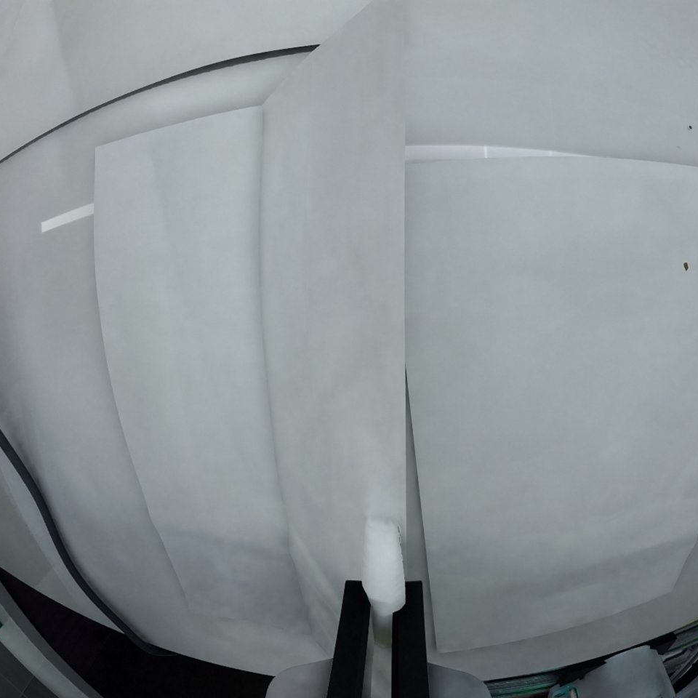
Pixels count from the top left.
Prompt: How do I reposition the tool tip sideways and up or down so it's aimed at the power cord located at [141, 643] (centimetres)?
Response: 23.6 centimeters to the left, 22.8 centimeters down

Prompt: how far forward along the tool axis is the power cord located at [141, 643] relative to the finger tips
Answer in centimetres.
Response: 7.3 centimeters

